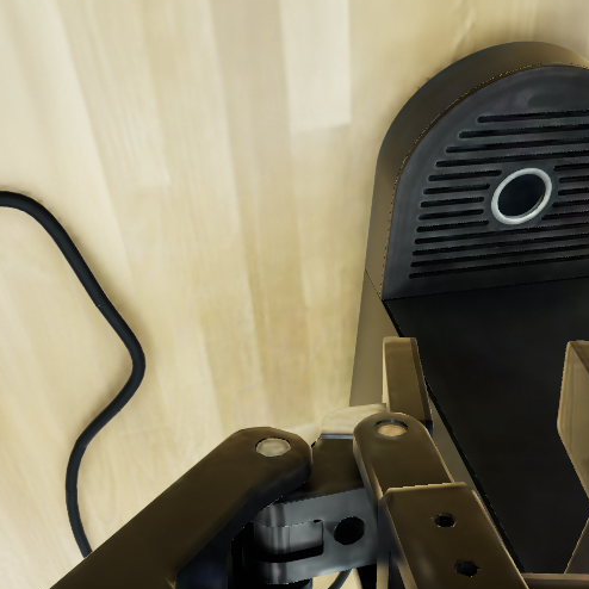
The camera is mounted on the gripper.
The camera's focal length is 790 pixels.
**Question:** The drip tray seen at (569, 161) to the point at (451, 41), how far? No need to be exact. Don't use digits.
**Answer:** Seven centimetres.

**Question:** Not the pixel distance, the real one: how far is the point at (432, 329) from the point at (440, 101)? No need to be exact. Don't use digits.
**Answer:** Ten centimetres.

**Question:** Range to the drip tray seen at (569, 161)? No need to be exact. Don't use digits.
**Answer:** Thirty-five centimetres.

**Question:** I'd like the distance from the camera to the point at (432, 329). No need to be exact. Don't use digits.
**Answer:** Thirty-six centimetres.

